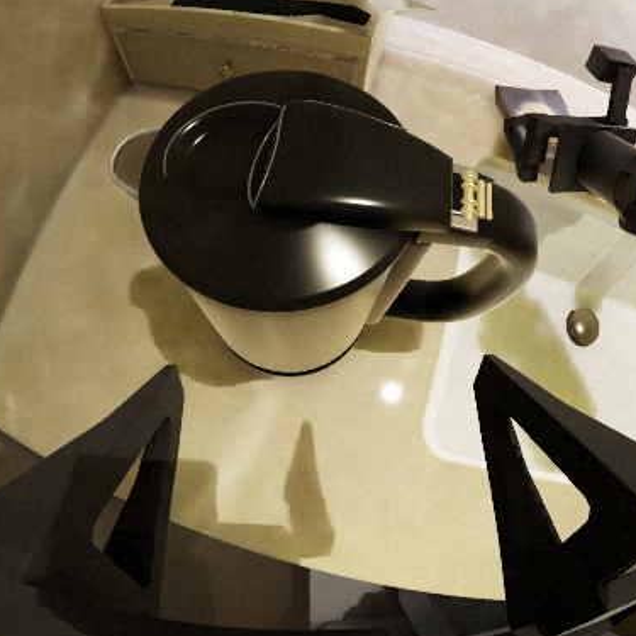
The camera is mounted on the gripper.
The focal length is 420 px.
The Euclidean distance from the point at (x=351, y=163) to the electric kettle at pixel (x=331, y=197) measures 1.6cm.
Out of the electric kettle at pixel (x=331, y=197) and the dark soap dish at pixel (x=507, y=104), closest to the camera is the electric kettle.
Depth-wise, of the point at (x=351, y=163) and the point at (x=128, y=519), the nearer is the point at (x=128, y=519).
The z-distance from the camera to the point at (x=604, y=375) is 47.5cm.
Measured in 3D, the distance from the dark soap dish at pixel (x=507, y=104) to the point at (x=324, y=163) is 34.7cm.
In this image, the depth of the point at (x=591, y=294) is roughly 49.6cm.
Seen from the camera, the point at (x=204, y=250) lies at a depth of 14.3cm.
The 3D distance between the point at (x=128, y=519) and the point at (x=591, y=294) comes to 58.9cm.
